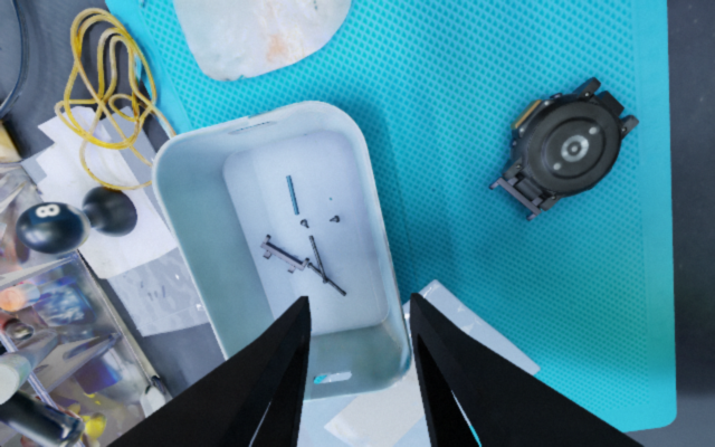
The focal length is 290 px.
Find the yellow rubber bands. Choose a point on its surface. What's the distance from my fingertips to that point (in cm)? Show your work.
Where the fingertips would meet: at (359, 307), depth ≈ 11.4 cm
Yellow rubber bands: at (132, 46), depth ≈ 13.9 cm
Forward = object depth − fingertip depth = 13.9 − 11.4 = 2.5 cm
Right of the fingertips ≈ -10.7 cm
Down from the fingertips ≈ -11.6 cm
Straight-line distance = √(forward² + right² + down²) = √(2.5² + (-10.7)² + (-11.6)²) = 16.0 cm
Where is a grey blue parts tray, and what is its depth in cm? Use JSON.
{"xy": [227, 180], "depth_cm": 15.6}
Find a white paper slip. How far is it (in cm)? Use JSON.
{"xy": [101, 258], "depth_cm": 17.6}
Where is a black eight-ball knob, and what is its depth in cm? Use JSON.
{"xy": [66, 221], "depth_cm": 13.4}
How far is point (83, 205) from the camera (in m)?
0.158
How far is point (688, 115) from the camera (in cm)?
13.9
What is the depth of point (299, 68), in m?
0.141
